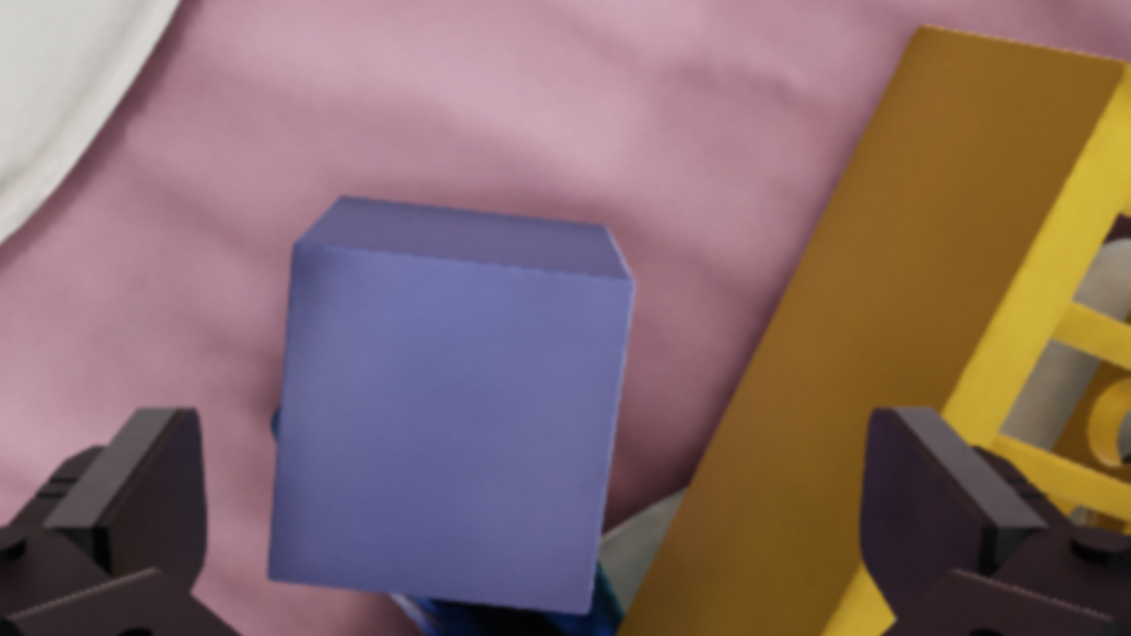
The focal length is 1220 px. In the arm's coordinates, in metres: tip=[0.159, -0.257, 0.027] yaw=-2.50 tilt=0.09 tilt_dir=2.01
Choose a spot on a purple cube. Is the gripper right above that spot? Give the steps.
Purple cube: pixel (516, 385)
Spot straight below the gripper: (530, 273)
Gap right in the image ≈ -0.003 m
Gap up in the image ≈ -0.022 m
Image right, in the arm's axes = (cos(yaw), sin(yaw)) = (cos(-2.50), sin(-2.50)) = (-0.801, -0.598)
Image up, in the arm's axes = (-sin(yaw), cos(yaw)) = (0.598, -0.801)
Move = gap right × image right + gap up × image up = -0.003 × (-0.801, -0.598) + (-0.022) × (0.598, -0.801) = (-0.011, 0.019) m
Target = tip + move = (0.159, -0.257) + (-0.011, 0.019) = (0.148, -0.238) m
Length of the move = √((-0.011)² + 0.019²) = 0.022 m
Lined up (within 0.02 m)? 0.022 ≥ 0.02, so no
